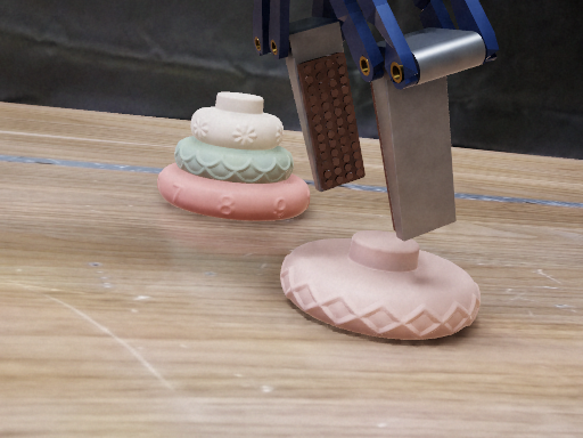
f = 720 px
1. Pixel column 47, row 82 — depth? [centimetres] Roughly is fine. Write numbers in words.
Seventy centimetres.
2. Pixel column 462, row 131: more than 40 centimetres from the lens or not? Answer yes or no.
Yes.
3. quick check: pixel column 557, row 154 or pixel column 260, row 436 closer to cam?
Pixel column 260, row 436.
4. What's the depth of pixel column 547, row 137 in this frame? [centimetres] Roughly is fine. Write numbers in words.
Eighty-two centimetres.
5. Find the distance between pixel column 573, row 11 and the camera. [centimetres] Roughly is fine. Write numbers in words.
Seventy-eight centimetres.
6. the depth at pixel column 153, row 420? [centimetres] Roughly is fine. Write numbers in words.
Eighteen centimetres.
7. Judging from the image, how far is pixel column 573, row 11 from pixel column 260, row 436? [centimetres] Roughly is fine. Write numbers in words.
Seventy-three centimetres.
